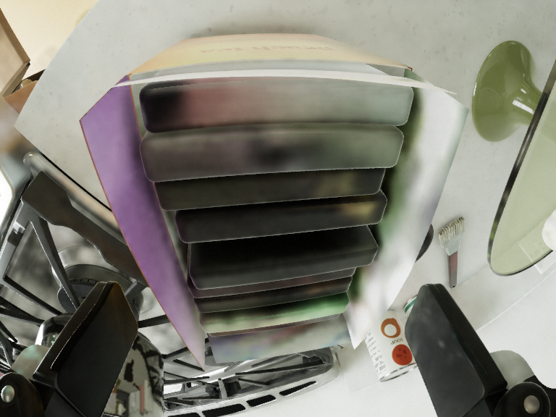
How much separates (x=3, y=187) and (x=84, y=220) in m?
0.078

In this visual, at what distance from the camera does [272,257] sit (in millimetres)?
101

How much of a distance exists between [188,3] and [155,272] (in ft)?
0.499

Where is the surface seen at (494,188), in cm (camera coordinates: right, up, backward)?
(28.6, 2.6, -28.9)

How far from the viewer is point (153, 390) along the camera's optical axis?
0.715 feet

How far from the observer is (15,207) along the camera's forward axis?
0.549 feet

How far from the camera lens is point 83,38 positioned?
123 mm

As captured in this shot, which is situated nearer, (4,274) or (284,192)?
(284,192)

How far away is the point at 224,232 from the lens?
3.54 inches

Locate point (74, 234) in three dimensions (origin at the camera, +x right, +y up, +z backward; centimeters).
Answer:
(-23.0, -3.0, -25.3)

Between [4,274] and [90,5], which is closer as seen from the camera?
[4,274]

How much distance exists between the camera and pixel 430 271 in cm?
38.4

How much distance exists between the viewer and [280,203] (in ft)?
0.294

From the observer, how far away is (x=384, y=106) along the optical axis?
0.228ft

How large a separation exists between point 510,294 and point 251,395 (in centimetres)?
56.0

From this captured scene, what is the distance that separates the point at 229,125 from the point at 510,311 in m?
0.587
